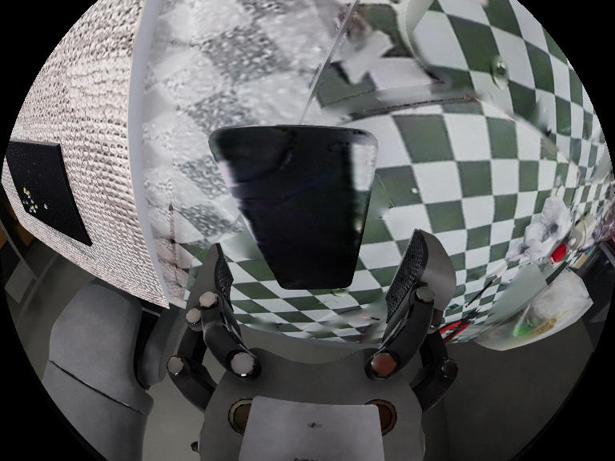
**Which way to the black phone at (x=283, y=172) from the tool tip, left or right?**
Left

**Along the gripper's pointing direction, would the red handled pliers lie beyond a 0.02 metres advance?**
No

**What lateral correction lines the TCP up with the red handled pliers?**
0.251 metres right

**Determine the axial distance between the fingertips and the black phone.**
0.011 metres

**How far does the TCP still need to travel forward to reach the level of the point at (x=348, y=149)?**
0.011 metres

